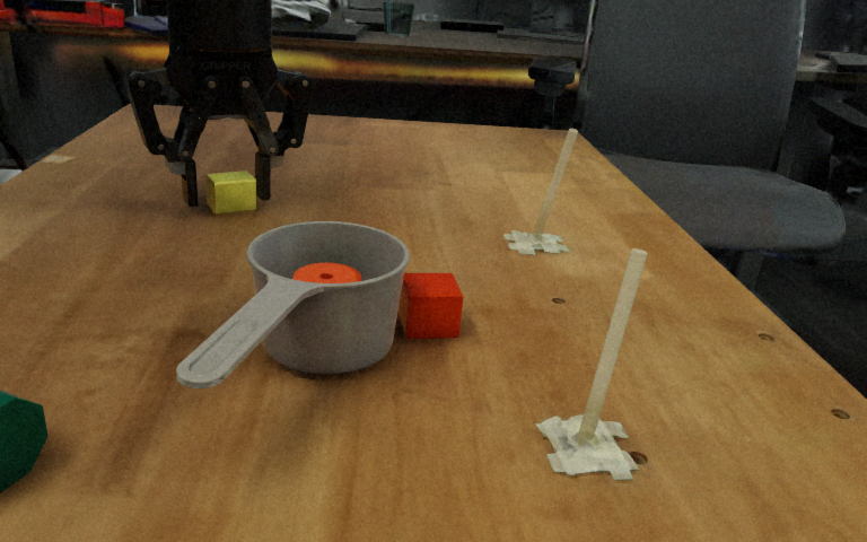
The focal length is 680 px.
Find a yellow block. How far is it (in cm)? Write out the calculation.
Pixel: (235, 197)
Edges: (206, 194), (256, 190)
Apparent size = √((256 - 206)² + (194 - 190)²) = 50 px
Real size ≈ 4.2 cm
Distance from the camera = focal length × real size / apparent size = 680 × 4.2 / 50 = 57.1 cm
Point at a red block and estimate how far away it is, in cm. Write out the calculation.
Pixel: (428, 312)
Edges: (431, 273), (431, 338)
Apparent size = 338 - 273 = 65 px
Real size ≈ 4.1 cm
Distance from the camera = focal length × real size / apparent size = 680 × 4.1 / 65 = 42.9 cm
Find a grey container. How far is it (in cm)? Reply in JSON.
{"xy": [323, 326], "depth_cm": 34.5}
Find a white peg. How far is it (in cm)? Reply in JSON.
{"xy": [593, 446], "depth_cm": 32.2}
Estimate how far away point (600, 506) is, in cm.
29.3
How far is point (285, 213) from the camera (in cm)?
57.8
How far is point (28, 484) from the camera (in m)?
0.279
